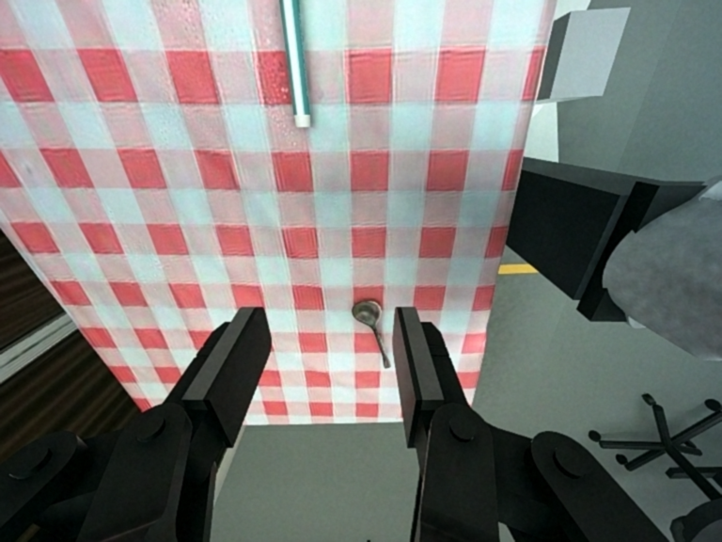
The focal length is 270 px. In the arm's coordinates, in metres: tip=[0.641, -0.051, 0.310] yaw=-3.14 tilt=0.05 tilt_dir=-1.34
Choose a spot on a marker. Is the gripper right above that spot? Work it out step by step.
Marker: pixel (301, 94)
Where the gripper would land: (353, 194)
Gap right in the picture ≈ -0.045 m
Gap up in the picture ≈ 0.092 m
Picture right, in the arm's axes = (cos(yaw), sin(yaw)) = (cos(-3.14), sin(-3.14)) = (-1.000, -0.002)
Picture up, in the arm's axes = (-sin(yaw), cos(yaw)) = (0.002, -1.000)
Move = gap right × picture right + gap up × picture up = -0.045 × (-1.000, -0.002) + 0.092 × (0.002, -1.000) = (0.045, -0.092) m
New position = tip + move = (0.641, -0.051) + (0.045, -0.092) = (0.686, -0.143) m
Length of the move = √(0.045² + (-0.092)²) = 0.102 m
Lined up (within 0.02 m)? 0.102 ≥ 0.02, so no
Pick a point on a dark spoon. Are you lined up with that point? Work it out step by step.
Dark spoon: pixel (361, 311)
Where the gripper would land: (353, 194)
Gap right in the picture ≈ 0.009 m
Gap up in the picture ≈ -0.159 m
Picture right, in the arm's axes = (cos(yaw), sin(yaw)) = (cos(-3.14), sin(-3.14)) = (-1.000, -0.002)
Picture up, in the arm's axes = (-sin(yaw), cos(yaw)) = (0.002, -1.000)
Move = gap right × picture right + gap up × picture up = 0.009 × (-1.000, -0.002) + (-0.159) × (0.002, -1.000) = (-0.009, 0.159) m
New position = tip + move = (0.641, -0.051) + (-0.009, 0.159) = (0.632, 0.108) m
Length of the move = √((-0.009)² + 0.159²) = 0.159 m
Lined up (within 0.02 m)? 0.159 ≥ 0.02, so no
